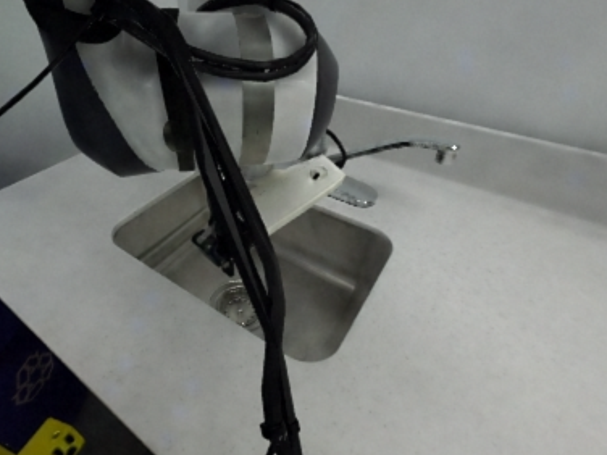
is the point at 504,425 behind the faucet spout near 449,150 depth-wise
no
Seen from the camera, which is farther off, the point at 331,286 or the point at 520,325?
the point at 331,286
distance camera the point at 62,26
116 mm
